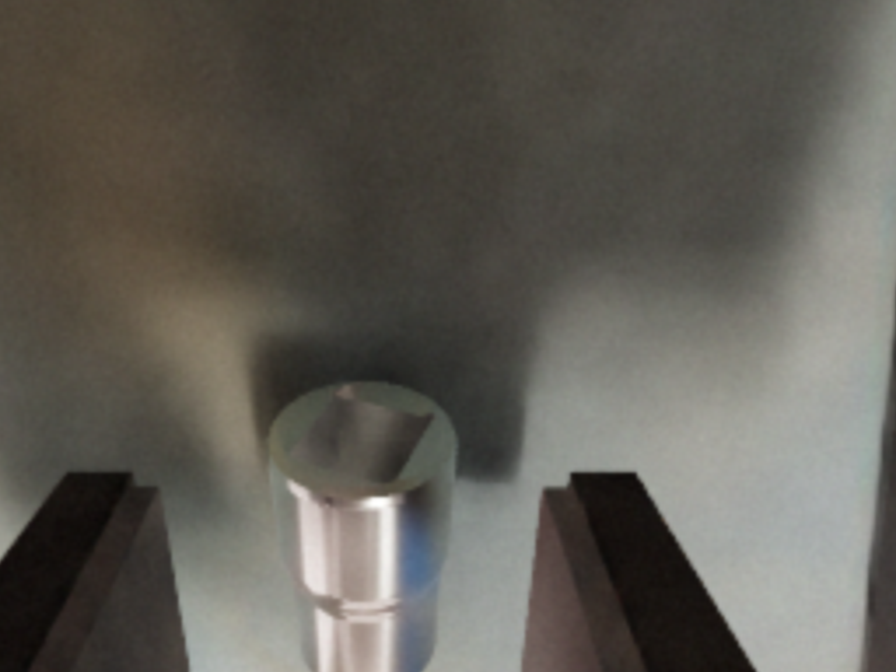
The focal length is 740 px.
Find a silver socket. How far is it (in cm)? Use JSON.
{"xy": [376, 551], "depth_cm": 8.1}
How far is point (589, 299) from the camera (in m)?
0.09
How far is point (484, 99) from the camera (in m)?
0.08
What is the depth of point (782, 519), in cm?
10.8
